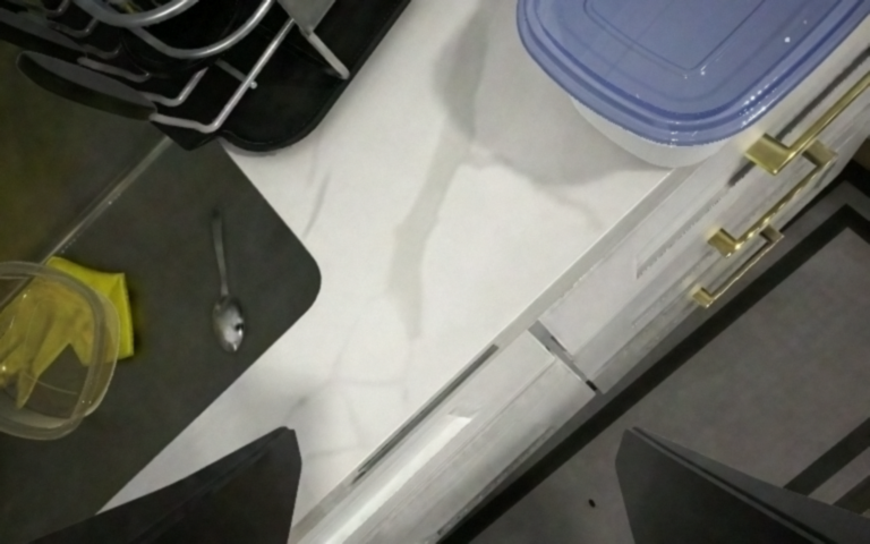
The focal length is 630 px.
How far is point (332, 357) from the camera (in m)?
0.34
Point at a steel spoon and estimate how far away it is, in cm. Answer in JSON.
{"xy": [233, 320], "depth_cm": 62.9}
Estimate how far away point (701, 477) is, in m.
0.08
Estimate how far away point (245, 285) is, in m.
0.64
